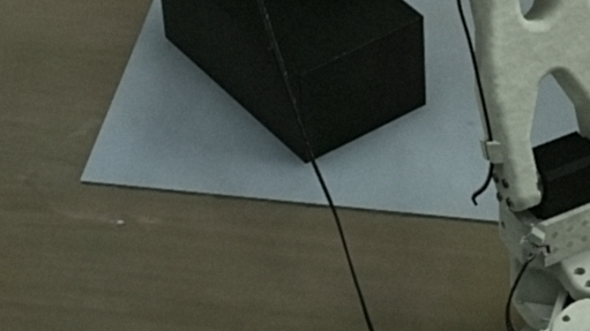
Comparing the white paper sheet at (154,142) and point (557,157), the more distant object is the white paper sheet at (154,142).
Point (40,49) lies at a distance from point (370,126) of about 0.21 meters.
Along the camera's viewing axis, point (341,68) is 1.35 meters out.
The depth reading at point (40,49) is 1.47 meters.
